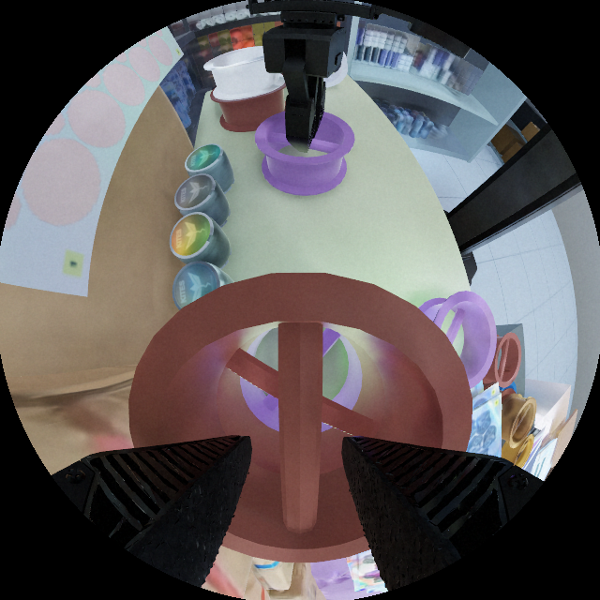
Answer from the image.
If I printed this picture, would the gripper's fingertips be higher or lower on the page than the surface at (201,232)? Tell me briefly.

In the picture, the gripper's fingertips appear lower than the surface at (201,232).

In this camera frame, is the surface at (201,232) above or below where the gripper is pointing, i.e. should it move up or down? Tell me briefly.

Nudge it up.

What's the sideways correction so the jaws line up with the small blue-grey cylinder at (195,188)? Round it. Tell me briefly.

Should be 12 centimetres left.

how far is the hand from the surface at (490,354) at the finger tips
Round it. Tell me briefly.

Approximately 26 centimetres.

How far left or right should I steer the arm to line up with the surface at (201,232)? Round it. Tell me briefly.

Estimate: 10 centimetres left.

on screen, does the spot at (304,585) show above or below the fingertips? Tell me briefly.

In the 2D image, the spot at (304,585) is below the fingertips.

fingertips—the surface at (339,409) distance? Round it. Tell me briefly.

My estimate: 6 centimetres.

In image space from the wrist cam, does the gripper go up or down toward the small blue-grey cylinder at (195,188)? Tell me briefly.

Shift up, then it points at the small blue-grey cylinder at (195,188).

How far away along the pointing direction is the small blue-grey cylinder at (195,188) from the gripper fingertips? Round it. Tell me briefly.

11 centimetres in the pointing direction.

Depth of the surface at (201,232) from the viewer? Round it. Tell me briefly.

Close to 19 centimetres.

